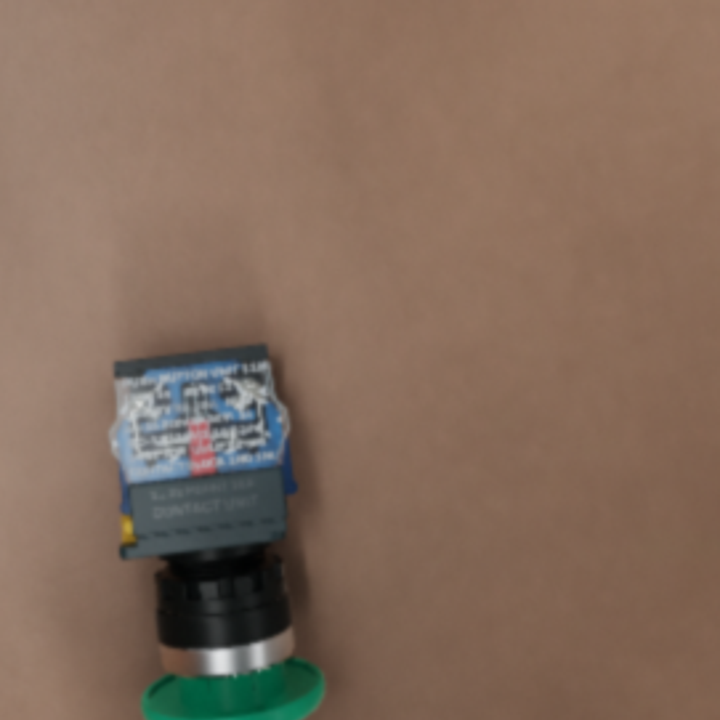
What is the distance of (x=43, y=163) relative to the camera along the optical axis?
0.222 metres

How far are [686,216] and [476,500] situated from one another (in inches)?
3.31

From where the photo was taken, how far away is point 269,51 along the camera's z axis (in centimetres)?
22.7

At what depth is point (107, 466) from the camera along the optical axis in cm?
22.9

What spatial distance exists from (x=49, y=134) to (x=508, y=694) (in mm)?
172

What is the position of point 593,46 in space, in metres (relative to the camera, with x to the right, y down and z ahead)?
(0.054, -0.075, 0.238)

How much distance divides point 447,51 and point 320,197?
0.046 metres

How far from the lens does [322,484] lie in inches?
9.31

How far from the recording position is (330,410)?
0.235m

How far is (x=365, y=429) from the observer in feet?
0.777

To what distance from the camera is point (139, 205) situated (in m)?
0.226

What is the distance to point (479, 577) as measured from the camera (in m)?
0.243

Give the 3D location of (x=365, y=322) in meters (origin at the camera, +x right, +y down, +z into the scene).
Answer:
(0.000, -0.009, 0.235)

